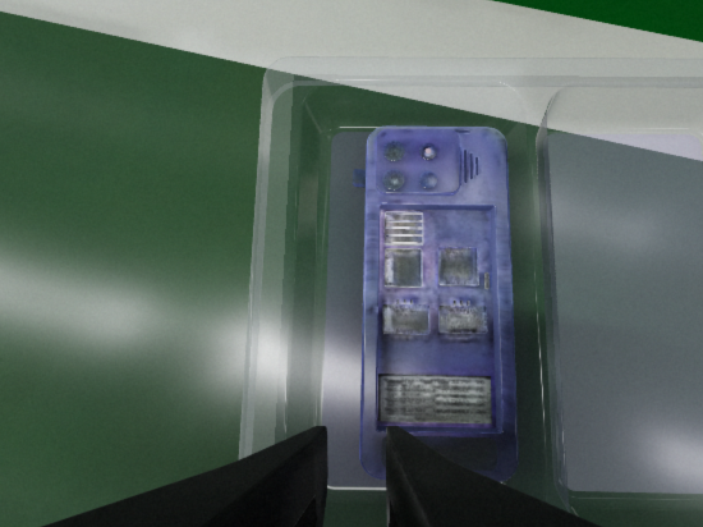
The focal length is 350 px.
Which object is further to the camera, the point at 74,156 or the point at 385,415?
the point at 74,156

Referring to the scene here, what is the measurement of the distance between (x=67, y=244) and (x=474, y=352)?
0.562ft

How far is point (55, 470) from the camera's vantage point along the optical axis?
14.0cm

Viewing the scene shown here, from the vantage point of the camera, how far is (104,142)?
16.4 cm

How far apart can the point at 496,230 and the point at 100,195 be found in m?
0.16

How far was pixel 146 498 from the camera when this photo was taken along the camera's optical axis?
3.2 centimetres

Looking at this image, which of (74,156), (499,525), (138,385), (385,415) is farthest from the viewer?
(74,156)

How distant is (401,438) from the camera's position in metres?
0.06

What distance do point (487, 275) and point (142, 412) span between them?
0.471 ft

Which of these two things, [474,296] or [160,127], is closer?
[474,296]

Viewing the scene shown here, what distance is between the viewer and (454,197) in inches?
5.08

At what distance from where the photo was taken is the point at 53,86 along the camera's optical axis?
171mm

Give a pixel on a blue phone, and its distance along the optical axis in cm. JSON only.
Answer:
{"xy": [444, 256], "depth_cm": 13.0}

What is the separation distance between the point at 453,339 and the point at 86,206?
0.16 metres

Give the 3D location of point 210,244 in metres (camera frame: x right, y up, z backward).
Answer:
(-0.057, 0.007, -0.151)

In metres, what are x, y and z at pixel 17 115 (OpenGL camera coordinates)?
(-0.145, 0.064, -0.170)

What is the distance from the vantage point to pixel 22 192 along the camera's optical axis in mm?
163

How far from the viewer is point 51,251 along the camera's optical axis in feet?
0.51
